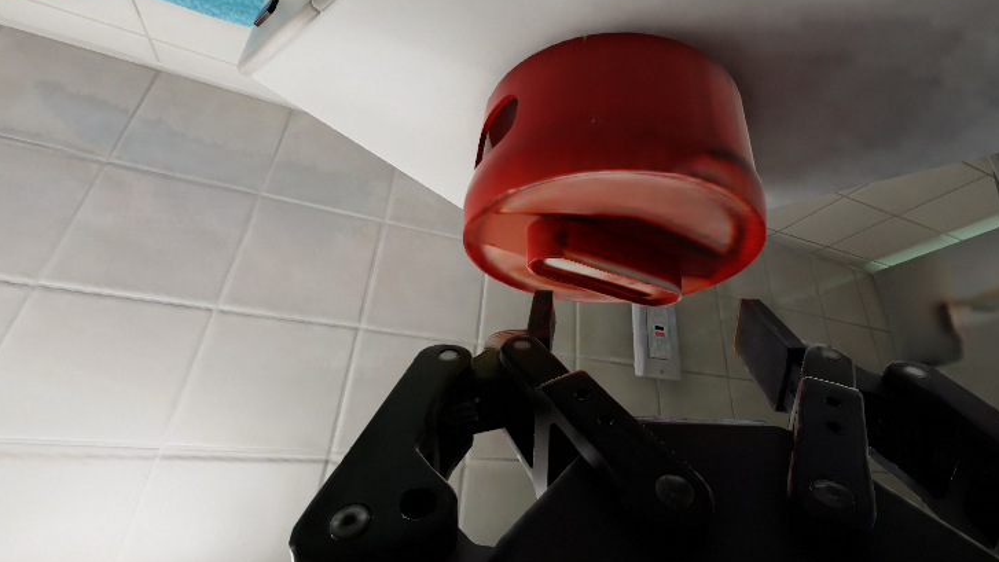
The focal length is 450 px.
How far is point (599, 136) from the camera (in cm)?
13.7
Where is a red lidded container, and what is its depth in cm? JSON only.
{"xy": [660, 146], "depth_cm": 13.6}
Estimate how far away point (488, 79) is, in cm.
18.0
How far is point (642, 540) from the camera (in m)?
0.068
